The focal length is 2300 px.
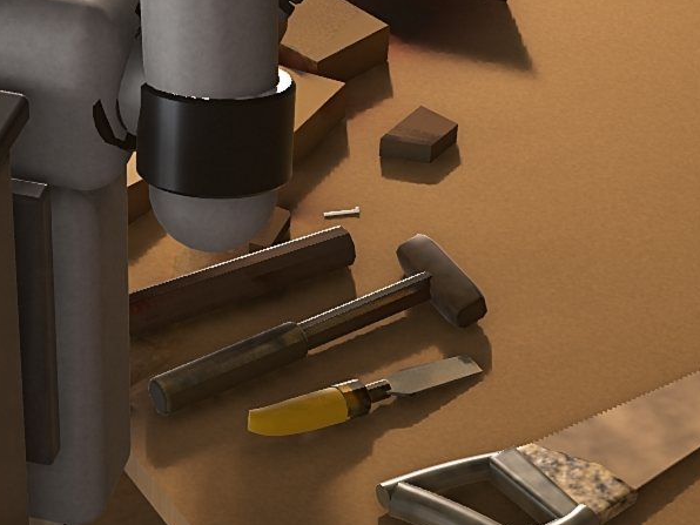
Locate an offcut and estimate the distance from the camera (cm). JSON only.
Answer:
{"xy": [424, 136], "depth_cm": 208.9}

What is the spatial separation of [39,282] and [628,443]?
55.5 cm

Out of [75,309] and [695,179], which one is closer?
[75,309]

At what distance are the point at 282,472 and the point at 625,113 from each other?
0.602 m

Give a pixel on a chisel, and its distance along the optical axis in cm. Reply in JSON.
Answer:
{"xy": [399, 382], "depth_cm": 182.7}

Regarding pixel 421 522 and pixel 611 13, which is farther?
pixel 611 13

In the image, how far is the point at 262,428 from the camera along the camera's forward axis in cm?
175.0

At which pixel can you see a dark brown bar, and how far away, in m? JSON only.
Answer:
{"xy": [188, 296], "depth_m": 1.874}

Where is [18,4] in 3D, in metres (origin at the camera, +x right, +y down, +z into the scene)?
(-0.197, -0.153, 1.363)

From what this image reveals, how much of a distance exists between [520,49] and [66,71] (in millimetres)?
956

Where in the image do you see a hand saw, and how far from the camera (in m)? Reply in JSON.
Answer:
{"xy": [572, 476], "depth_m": 1.738}

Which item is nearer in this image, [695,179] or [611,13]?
[695,179]

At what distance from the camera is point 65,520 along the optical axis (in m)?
1.582

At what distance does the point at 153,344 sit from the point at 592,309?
371 mm

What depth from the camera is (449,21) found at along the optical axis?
2.288m

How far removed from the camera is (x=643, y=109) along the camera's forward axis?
7.148 feet

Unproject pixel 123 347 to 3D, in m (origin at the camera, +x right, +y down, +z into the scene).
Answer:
(-0.153, 0.057, 1.559)

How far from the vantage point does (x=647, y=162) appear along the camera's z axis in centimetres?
210.9

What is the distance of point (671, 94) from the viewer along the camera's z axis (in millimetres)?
2202

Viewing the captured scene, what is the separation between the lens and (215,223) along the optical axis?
1.383m

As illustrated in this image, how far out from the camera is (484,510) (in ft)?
5.686
